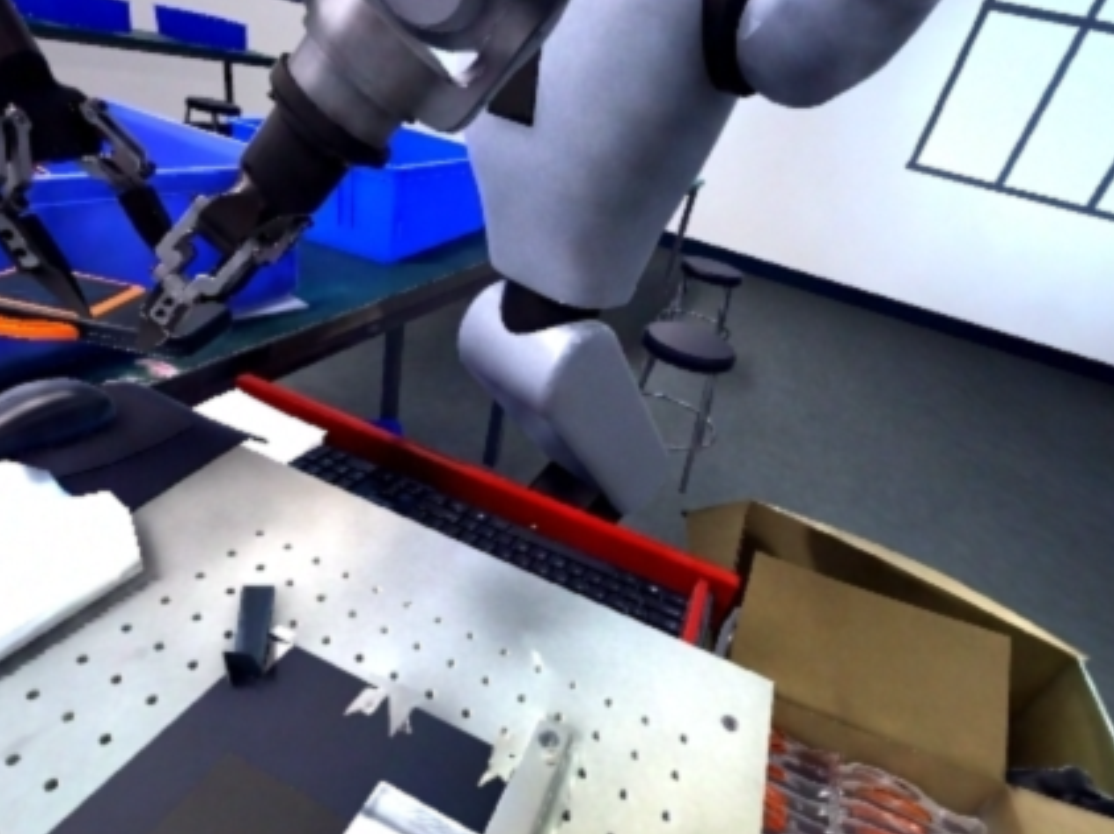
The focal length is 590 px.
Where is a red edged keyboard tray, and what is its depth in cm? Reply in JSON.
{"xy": [708, 592], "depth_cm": 57.4}
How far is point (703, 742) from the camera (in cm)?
36.7
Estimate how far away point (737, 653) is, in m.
0.688
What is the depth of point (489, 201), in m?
0.648
